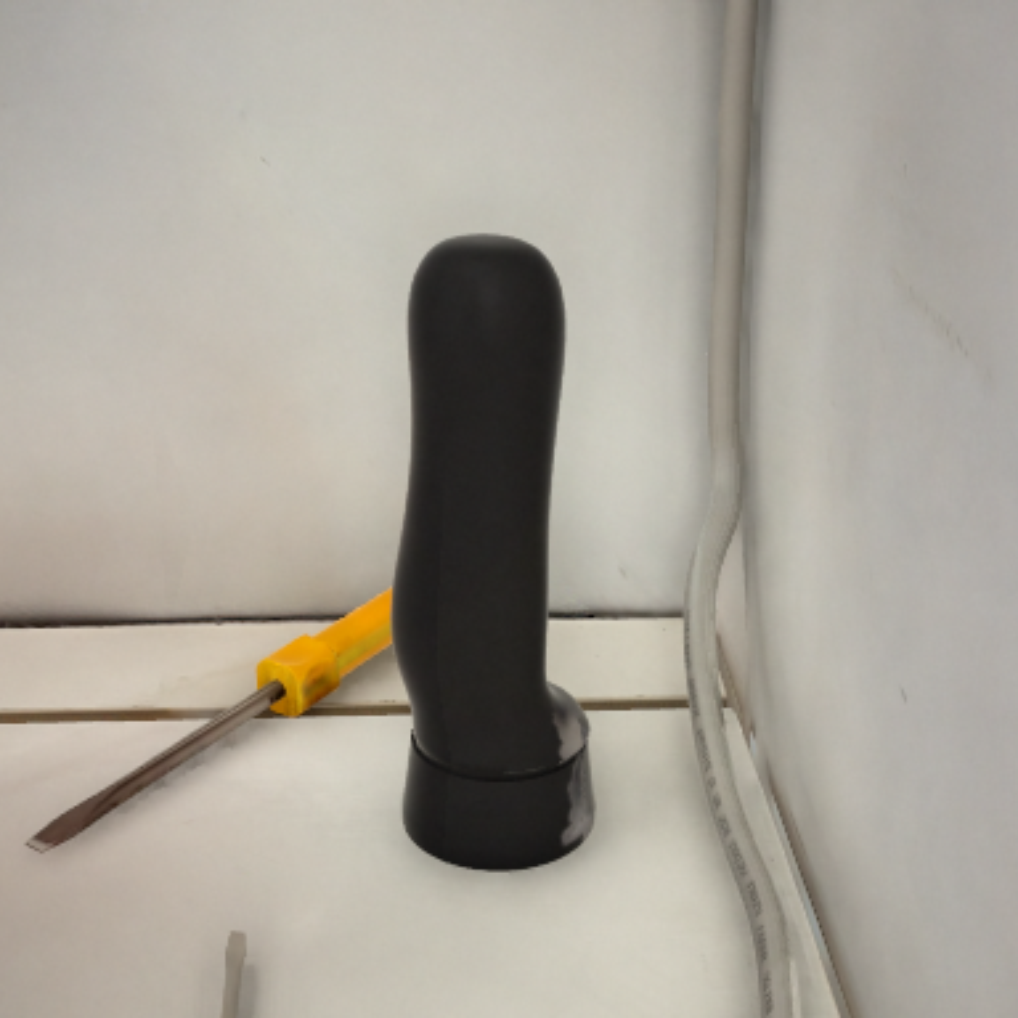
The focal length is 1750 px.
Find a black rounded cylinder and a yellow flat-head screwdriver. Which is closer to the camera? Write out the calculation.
Black rounded cylinder: pixel (483, 528), depth ≈ 36.7 cm
Yellow flat-head screwdriver: pixel (332, 650), depth ≈ 46.7 cm
Compare the depths: 36.7 < 46.7
Closer to the camera: black rounded cylinder
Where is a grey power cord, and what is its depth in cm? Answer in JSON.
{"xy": [735, 19], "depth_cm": 43.6}
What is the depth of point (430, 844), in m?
0.400
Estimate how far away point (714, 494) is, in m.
0.466
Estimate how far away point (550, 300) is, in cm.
35.5
